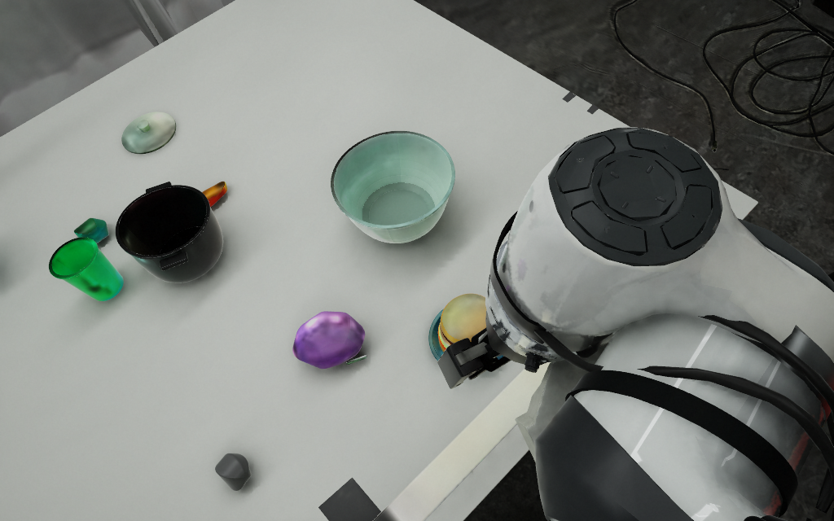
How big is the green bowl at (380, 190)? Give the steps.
Actual size ≈ 15.8 cm
Opposite edges: (356, 143), (436, 223)
Size in the image = √((436 - 356)² + (223 - 143)²) = 113 px
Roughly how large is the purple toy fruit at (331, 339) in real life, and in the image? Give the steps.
Actual size ≈ 7.6 cm
Opposite edges: (299, 327), (359, 351)
Size in the image = √((359 - 299)² + (351 - 327)²) = 65 px
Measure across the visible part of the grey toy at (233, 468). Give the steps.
Actual size ≈ 3.7 cm
Opposite edges: (222, 457), (246, 481)
Size in the image = √((246 - 222)² + (481 - 457)²) = 34 px
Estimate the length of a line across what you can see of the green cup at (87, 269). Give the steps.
Actual size ≈ 6.0 cm
Opposite edges: (77, 288), (99, 249)
Size in the image = √((99 - 77)² + (288 - 249)²) = 45 px
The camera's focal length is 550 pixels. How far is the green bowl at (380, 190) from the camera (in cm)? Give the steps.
Depth = focal length · actual size / size in the image = 550 · 15.8 / 113 = 76.9 cm
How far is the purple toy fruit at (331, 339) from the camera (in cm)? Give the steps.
Depth = focal length · actual size / size in the image = 550 · 7.6 / 65 = 64.3 cm
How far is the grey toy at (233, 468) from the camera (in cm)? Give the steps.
Depth = focal length · actual size / size in the image = 550 · 3.7 / 34 = 59.9 cm
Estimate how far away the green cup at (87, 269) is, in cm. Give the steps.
Depth = focal length · actual size / size in the image = 550 · 6.0 / 45 = 73.3 cm
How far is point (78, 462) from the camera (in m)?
0.648
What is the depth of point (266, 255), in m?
0.769
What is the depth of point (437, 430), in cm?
62.4
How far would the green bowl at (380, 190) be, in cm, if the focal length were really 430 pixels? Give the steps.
Depth = focal length · actual size / size in the image = 430 · 15.8 / 113 = 60.1 cm
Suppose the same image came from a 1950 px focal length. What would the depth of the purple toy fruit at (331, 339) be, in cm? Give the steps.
Depth = focal length · actual size / size in the image = 1950 · 7.6 / 65 = 228.0 cm
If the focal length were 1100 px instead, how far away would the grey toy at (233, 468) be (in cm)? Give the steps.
Depth = focal length · actual size / size in the image = 1100 · 3.7 / 34 = 119.7 cm
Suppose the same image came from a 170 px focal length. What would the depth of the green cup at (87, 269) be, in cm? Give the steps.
Depth = focal length · actual size / size in the image = 170 · 6.0 / 45 = 22.7 cm
